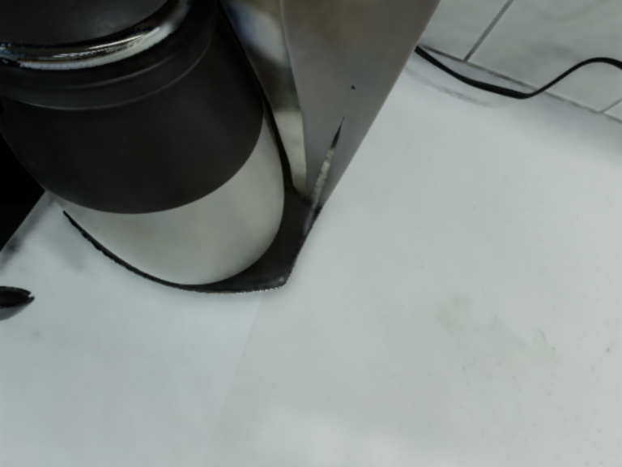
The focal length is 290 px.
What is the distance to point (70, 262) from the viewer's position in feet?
0.818

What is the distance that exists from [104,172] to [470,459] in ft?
1.120

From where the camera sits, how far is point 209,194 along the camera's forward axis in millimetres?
136

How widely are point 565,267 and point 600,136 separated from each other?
0.210 m

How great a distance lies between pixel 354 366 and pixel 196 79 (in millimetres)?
248

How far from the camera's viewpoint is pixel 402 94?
35.7 cm

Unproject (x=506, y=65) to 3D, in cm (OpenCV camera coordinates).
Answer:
(25.5, -21.9, 37.3)

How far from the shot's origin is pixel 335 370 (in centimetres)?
25.5

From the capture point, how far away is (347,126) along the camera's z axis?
13.1 centimetres

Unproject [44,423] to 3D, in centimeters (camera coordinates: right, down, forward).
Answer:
(-20.1, 14.3, 21.5)

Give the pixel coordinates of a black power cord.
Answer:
[479, 85]

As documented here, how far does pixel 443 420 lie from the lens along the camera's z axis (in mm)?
256

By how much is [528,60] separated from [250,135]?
1.353 ft

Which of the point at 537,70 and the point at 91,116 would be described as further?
the point at 537,70

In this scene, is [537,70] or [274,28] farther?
[537,70]

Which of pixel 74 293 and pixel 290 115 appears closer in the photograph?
pixel 290 115

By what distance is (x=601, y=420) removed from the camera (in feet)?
0.909

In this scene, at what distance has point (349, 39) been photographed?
0.090 m
